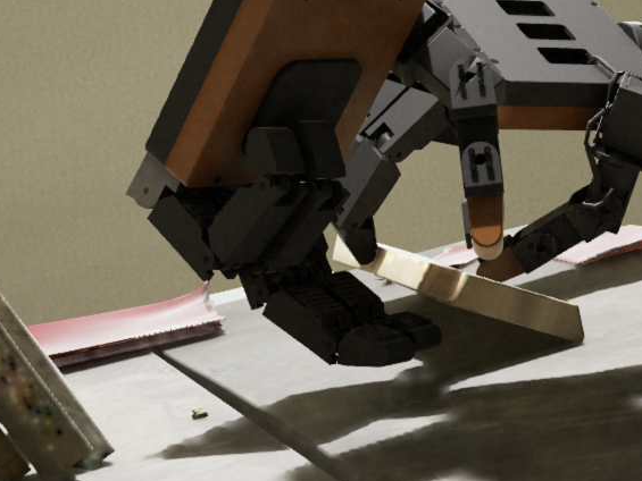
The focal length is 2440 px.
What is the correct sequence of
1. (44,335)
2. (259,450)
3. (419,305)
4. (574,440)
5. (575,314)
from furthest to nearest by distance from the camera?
(44,335), (419,305), (575,314), (259,450), (574,440)

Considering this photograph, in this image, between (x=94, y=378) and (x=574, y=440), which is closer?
(x=574, y=440)

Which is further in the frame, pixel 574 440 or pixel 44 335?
pixel 44 335

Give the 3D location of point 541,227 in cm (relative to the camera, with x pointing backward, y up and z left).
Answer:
(-147.6, 0.8, -13.3)

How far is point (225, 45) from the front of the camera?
1.196 m

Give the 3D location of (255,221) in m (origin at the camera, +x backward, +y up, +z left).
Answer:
(-1.203, 0.009, 0.032)

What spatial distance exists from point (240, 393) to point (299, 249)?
176 mm

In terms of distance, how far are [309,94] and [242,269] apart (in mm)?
96

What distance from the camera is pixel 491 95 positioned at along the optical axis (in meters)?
1.273

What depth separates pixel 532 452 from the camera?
3.282ft

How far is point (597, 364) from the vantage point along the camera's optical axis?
3.878ft

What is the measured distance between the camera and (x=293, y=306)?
1.266 metres

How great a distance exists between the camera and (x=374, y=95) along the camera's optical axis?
50.95 inches

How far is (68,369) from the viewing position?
5.704 ft

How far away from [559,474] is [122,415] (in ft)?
1.717

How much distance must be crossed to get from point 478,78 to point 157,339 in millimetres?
514

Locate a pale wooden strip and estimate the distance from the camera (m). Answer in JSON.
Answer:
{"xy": [541, 310], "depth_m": 1.253}

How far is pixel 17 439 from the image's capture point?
3.997 ft
